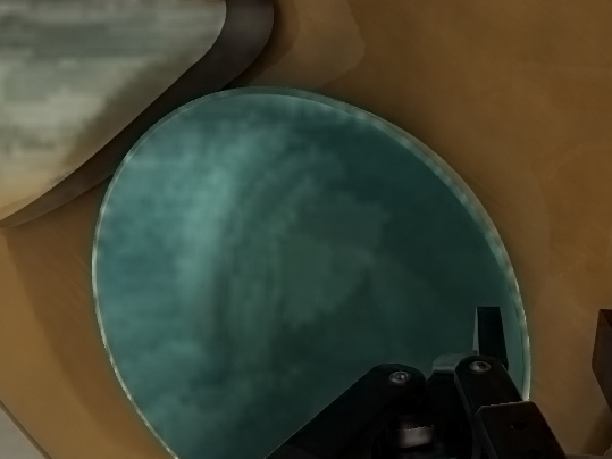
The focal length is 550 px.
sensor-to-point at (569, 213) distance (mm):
193
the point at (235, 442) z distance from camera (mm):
237
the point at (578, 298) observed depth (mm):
198
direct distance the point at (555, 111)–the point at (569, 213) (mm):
40
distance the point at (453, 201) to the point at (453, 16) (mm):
73
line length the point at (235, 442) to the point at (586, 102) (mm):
206
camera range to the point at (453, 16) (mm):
196
